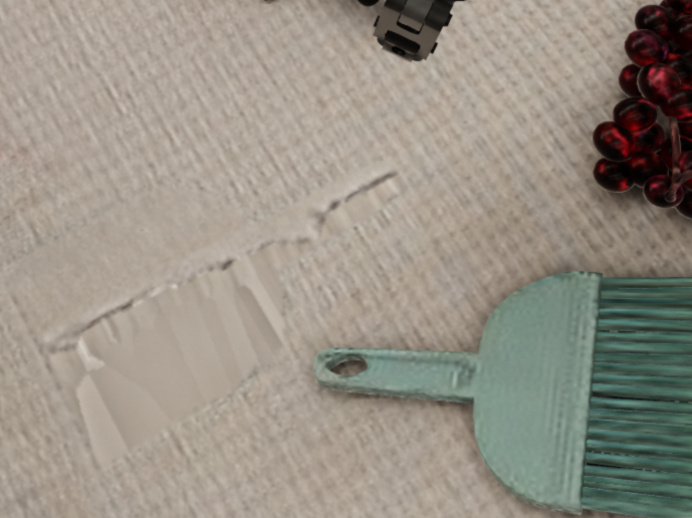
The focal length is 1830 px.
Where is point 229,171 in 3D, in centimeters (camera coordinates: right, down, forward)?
(-5.9, -4.5, 92.3)

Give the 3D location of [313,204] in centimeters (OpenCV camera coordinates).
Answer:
(-1.6, -2.7, 90.6)

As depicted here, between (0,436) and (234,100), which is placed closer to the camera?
(0,436)

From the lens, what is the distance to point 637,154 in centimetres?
86.8

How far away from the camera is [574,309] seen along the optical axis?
845 millimetres

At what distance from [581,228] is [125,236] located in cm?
22.7

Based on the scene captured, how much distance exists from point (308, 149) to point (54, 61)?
15.6 cm

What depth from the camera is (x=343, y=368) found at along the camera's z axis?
86.1cm

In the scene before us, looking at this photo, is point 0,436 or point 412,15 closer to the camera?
point 412,15

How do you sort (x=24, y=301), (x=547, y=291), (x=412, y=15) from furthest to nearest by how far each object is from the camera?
(x=24, y=301), (x=547, y=291), (x=412, y=15)

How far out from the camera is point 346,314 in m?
0.87

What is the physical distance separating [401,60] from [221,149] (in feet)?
0.34

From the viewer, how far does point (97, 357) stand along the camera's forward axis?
88.4cm

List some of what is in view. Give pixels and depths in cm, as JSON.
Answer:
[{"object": "green brush", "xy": [511, 391], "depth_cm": 83.1}]

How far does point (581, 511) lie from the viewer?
80.3 centimetres

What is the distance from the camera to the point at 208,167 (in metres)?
0.93

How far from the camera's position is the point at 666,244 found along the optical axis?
0.86 metres

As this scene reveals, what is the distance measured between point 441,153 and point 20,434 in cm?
24.7
